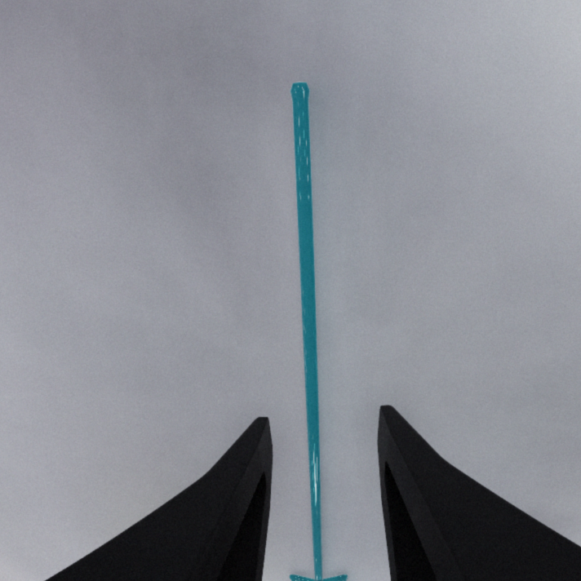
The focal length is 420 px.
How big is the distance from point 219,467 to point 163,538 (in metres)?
0.025

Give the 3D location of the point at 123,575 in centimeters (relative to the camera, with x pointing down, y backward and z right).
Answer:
(3.8, -4.5, -2.2)

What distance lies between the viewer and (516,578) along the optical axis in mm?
37

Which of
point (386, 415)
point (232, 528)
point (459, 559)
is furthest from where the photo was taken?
point (386, 415)

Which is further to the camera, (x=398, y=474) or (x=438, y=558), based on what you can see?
(x=398, y=474)

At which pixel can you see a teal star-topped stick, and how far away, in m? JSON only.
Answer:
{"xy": [303, 90], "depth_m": 0.093}

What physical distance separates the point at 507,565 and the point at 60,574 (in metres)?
0.057

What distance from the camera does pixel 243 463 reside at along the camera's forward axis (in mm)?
81

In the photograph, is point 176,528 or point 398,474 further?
point 398,474

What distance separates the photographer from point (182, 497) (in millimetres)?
67

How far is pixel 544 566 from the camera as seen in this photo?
1.47 inches

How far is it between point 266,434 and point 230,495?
35mm

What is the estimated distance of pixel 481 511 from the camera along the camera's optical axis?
5.2 centimetres

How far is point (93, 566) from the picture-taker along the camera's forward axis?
1.79 inches

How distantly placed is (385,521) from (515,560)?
5.7cm

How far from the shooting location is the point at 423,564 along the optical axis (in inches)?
3.07

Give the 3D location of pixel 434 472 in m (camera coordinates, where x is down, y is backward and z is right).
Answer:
(0.032, -0.067, 0.025)

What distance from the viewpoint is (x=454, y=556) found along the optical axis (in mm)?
44
